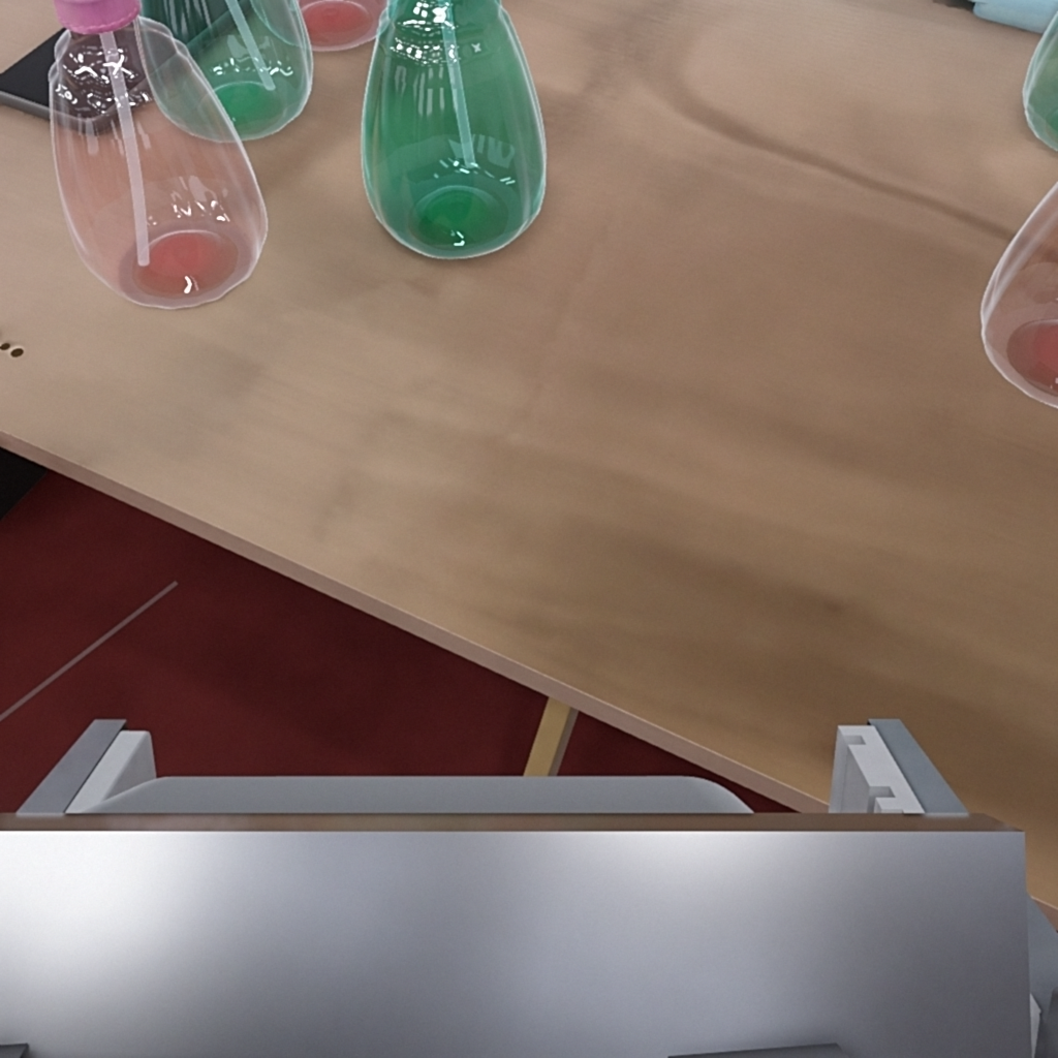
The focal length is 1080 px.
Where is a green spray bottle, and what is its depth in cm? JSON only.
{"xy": [428, 95], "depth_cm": 45.8}
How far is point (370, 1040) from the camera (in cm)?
2.1
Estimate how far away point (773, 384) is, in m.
0.486
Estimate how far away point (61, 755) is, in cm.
118.3
